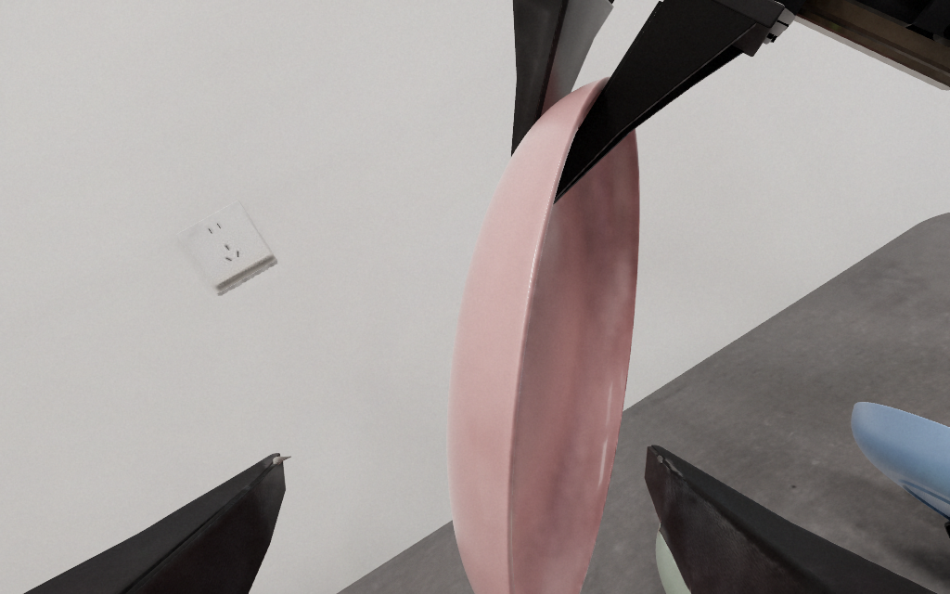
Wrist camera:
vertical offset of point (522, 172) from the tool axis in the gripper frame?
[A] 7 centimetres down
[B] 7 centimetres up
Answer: [B] 7 centimetres up
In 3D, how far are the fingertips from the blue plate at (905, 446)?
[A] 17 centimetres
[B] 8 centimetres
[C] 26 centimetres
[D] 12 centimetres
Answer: [C] 26 centimetres
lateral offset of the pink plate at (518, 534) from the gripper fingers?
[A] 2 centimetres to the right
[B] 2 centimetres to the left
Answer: [A] 2 centimetres to the right
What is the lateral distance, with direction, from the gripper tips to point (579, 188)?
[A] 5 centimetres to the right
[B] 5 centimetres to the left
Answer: [A] 5 centimetres to the right
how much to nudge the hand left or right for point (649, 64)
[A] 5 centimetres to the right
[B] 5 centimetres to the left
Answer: [A] 5 centimetres to the right
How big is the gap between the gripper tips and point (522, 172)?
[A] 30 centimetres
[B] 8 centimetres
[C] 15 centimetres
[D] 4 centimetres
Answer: [B] 8 centimetres
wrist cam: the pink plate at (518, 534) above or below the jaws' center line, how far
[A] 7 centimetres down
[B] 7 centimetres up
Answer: [A] 7 centimetres down
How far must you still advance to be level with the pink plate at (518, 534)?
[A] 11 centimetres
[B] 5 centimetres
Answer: [B] 5 centimetres
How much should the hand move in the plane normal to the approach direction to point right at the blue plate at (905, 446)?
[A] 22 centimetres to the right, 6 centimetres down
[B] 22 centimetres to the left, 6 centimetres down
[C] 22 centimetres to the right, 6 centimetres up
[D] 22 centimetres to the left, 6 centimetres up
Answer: [A] 22 centimetres to the right, 6 centimetres down
